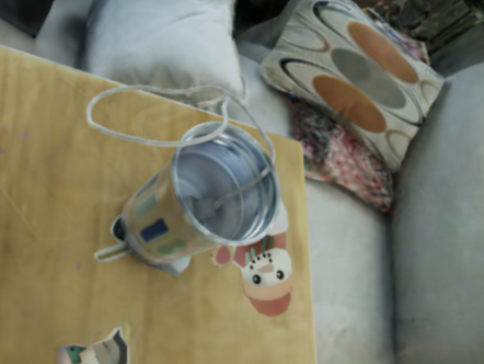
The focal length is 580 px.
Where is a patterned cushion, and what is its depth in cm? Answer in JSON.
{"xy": [332, 35], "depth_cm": 141.2}
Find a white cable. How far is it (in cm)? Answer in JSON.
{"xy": [225, 104], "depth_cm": 47.3}
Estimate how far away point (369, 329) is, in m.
1.373
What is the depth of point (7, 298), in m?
0.429
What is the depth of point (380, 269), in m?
1.466
